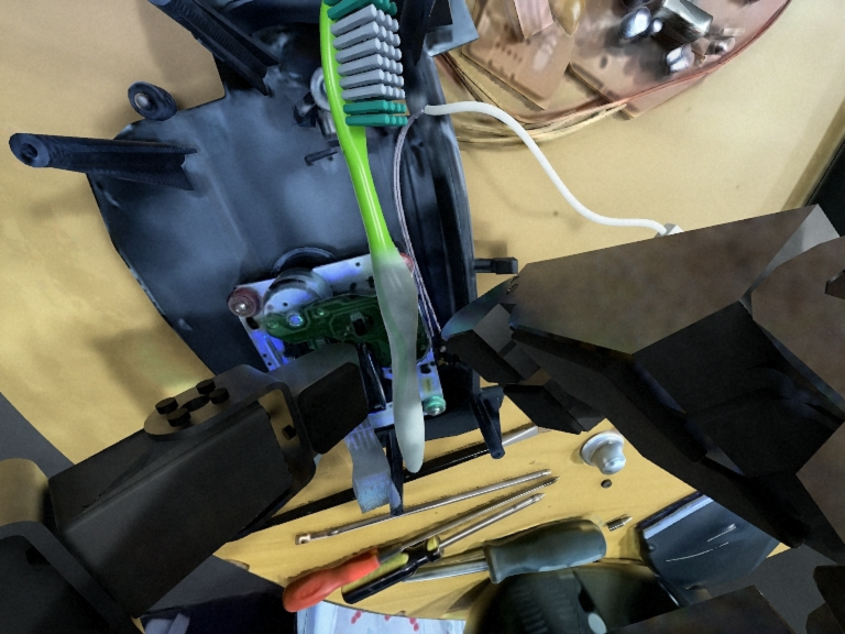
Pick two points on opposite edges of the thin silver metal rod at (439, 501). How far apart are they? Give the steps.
Real size ~ 20.1 cm
Opposite edges: (295, 540), (551, 472)
Size in pixels = sqrt((551 - 295)**2 + (540 - 472)**2) = 265 px
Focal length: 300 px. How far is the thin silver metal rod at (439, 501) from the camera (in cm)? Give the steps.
Depth = focal length * real size / size in pixels = 300 * 20.1 / 265 = 22.8 cm
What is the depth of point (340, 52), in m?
0.066
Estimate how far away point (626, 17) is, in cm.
10.6
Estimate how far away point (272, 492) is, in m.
0.079
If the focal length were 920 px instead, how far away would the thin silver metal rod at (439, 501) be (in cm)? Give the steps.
Depth = focal length * real size / size in pixels = 920 * 20.1 / 265 = 69.8 cm
